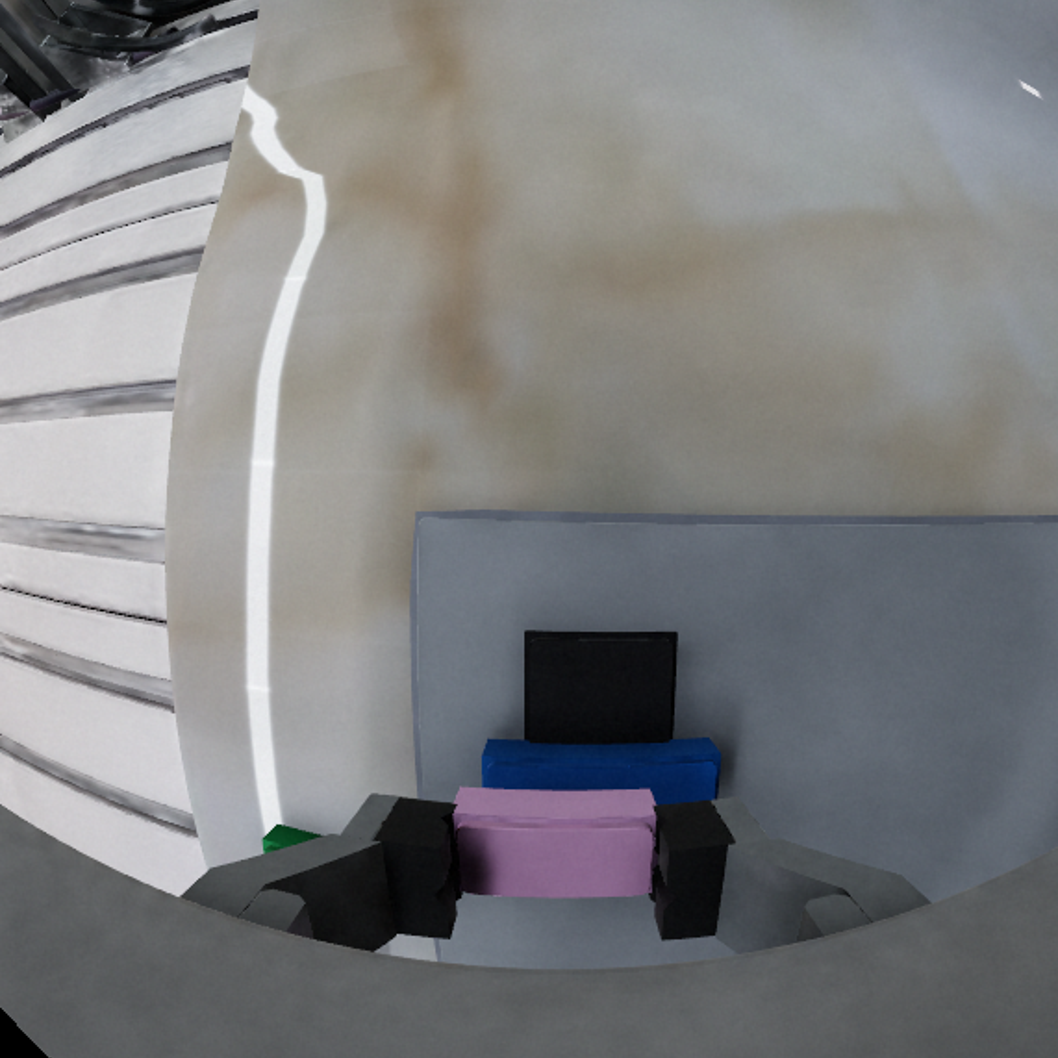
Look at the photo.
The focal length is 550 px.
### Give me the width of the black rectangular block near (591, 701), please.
About 32 mm, judging by the image.

